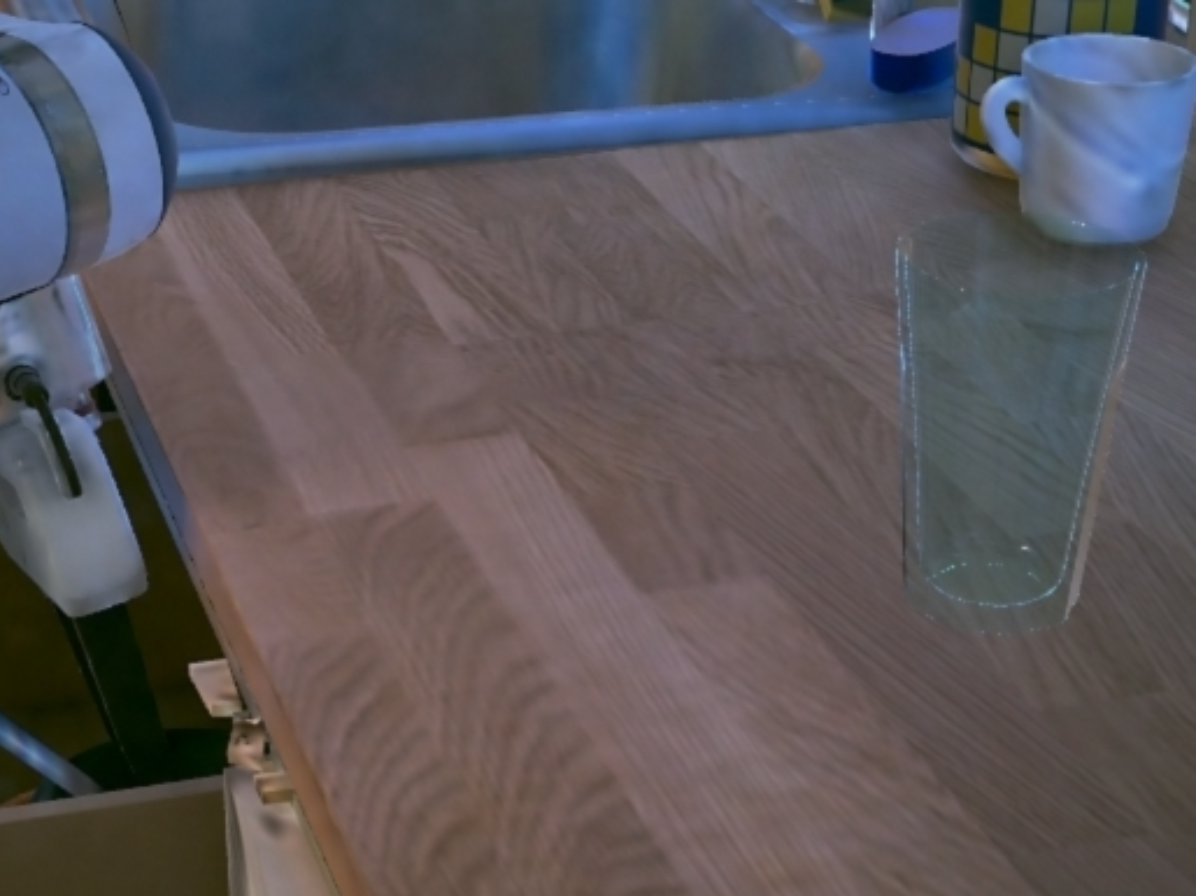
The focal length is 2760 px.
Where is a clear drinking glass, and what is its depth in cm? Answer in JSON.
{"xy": [1043, 331], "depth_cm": 91.9}
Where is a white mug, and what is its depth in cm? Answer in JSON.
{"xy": [1122, 126], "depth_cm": 128.6}
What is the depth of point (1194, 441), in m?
1.129
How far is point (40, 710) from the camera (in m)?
1.364
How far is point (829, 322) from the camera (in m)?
1.244
